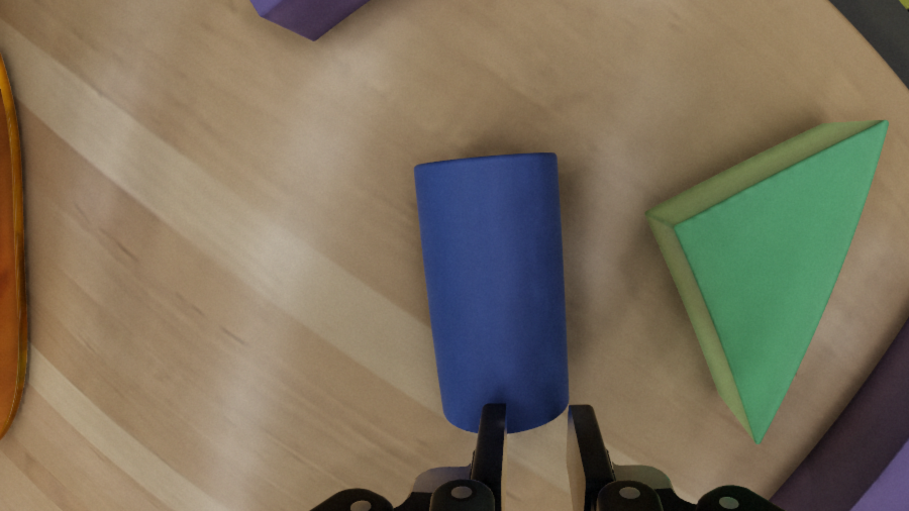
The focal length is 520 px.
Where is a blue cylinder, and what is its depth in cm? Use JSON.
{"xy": [488, 245], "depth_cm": 12.5}
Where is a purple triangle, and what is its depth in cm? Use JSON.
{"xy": [877, 442], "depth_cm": 15.6}
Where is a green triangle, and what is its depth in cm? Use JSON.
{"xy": [759, 251], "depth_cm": 12.6}
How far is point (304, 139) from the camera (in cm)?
15.4
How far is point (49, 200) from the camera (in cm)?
15.9
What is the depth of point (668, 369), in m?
0.18
